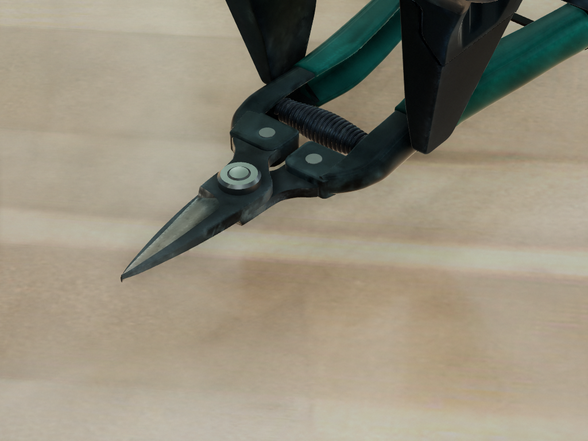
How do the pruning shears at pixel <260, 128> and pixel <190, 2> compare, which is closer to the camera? pruning shears at pixel <260, 128>
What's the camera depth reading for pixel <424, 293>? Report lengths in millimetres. 501
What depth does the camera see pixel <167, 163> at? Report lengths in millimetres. 544
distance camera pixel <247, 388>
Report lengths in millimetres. 477
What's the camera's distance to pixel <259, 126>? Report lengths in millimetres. 512
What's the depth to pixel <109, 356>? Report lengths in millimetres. 486
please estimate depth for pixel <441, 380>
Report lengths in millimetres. 477
